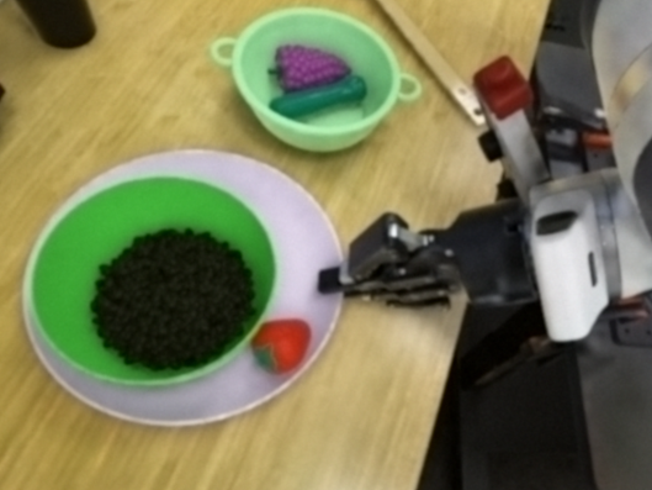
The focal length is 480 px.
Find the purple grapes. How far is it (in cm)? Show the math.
Location: (300, 63)
Endpoints: (267, 73), (340, 58)
Span in pixels = sqrt((340 - 267)^2 + (73 - 58)^2) = 75 px
True span ≈ 8.0 cm
Depth = focal length * true span / span in pixels = 480 * 8.0 / 75 = 51.2 cm
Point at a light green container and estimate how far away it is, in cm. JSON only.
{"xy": [353, 128], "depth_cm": 42.9}
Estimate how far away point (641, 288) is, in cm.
30.6
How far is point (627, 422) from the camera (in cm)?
47.4
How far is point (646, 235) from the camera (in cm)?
27.3
